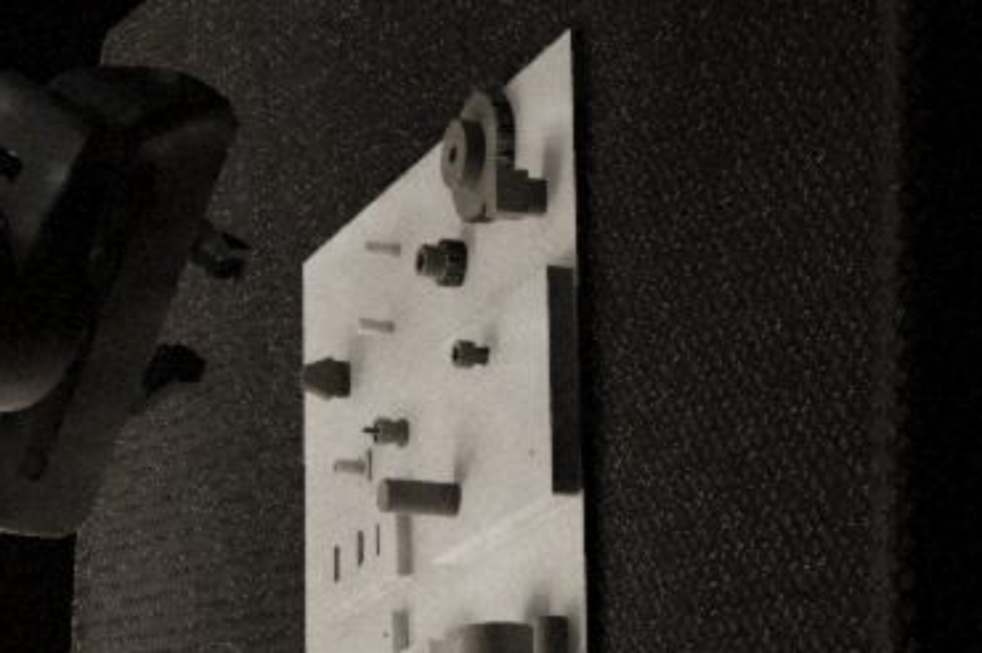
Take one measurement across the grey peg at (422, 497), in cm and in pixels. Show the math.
Physical span ≈ 4.0 cm
Edge pixels: (376, 494), (461, 500)
Apparent span = sqrt((461 - 376)^2 + (500 - 494)^2) = 85 px
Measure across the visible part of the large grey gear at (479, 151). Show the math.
Physical span ≈ 6.4 cm
Edge pixels: (479, 90), (479, 222)
Apparent span = 222 - 90 = 132 px
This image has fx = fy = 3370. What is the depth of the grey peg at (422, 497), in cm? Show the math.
Depth = focal length * physical span / apparent span = 3370 * 4.0 / 85 = 158.6 cm
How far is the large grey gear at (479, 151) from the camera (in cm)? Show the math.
Depth = focal length * physical span / apparent span = 3370 * 6.4 / 132 = 163.4 cm
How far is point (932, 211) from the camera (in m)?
1.220
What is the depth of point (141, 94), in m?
1.334
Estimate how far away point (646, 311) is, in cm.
143.9
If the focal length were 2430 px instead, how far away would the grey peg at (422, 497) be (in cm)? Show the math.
Depth = focal length * physical span / apparent span = 2430 * 4.0 / 85 = 114.4 cm
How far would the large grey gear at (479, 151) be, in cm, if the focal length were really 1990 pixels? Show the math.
Depth = focal length * physical span / apparent span = 1990 * 6.4 / 132 = 96.5 cm
